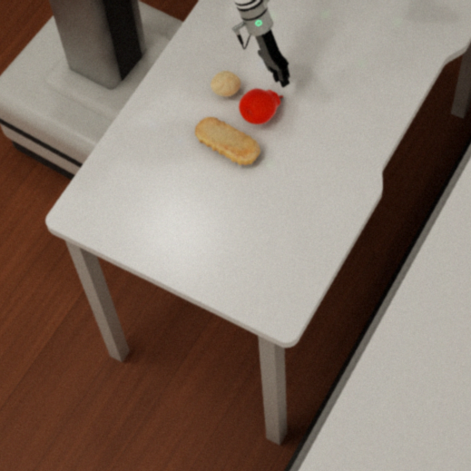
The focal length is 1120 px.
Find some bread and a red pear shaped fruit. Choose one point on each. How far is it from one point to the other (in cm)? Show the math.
Bread: at (237, 146), depth ≈ 236.9 cm
Red pear shaped fruit: at (262, 105), depth ≈ 237.7 cm
Offset across the image ≈ 10.3 cm
Depth offset = 237.7 - 236.9 = 0.8 cm
Total distance = √(offset across the image² + depth offset²) = √(10.3² + 0.8²) = 10.3 cm
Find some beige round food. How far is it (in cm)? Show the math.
Position in the image: (224, 84)
Opposite edges: (216, 93), (235, 74)
Apparent size = √((235 - 216)² + (93 - 74)²) = 27 px
Real size ≈ 5.9 cm
Distance = focal length × real size / apparent size = 1120 × 5.9 / 27 = 244.7 cm
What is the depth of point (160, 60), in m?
2.537
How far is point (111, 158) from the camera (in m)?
2.430
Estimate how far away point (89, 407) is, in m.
2.963
